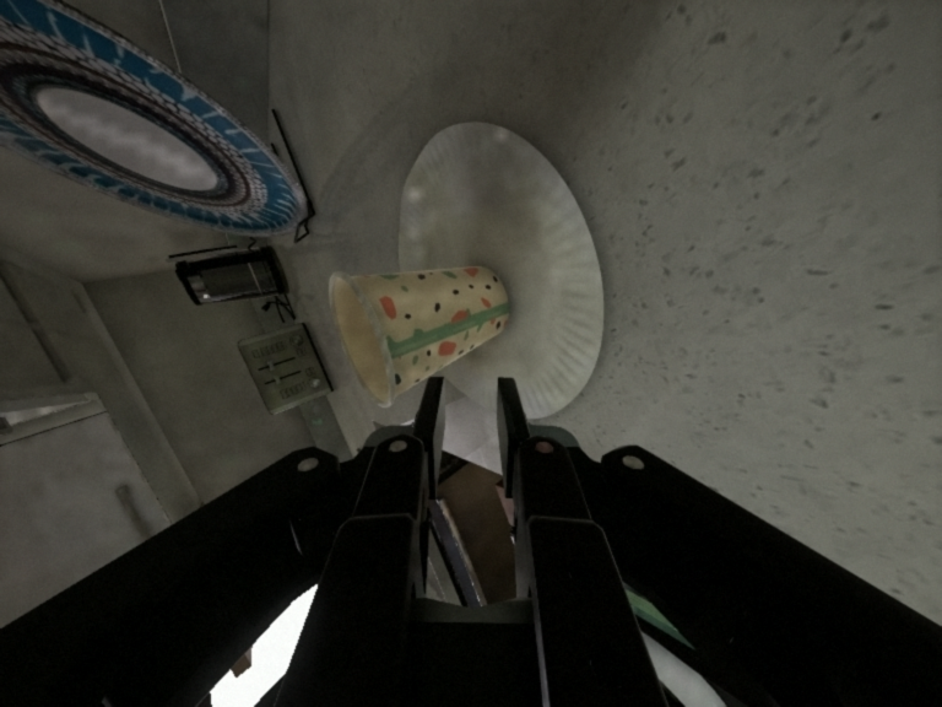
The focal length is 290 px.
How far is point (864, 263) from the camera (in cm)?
9.9
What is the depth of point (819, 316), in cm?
11.1
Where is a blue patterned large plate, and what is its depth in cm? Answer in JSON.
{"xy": [139, 114], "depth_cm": 36.6}
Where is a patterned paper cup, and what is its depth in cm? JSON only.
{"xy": [413, 329], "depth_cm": 17.2}
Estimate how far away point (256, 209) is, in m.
0.55
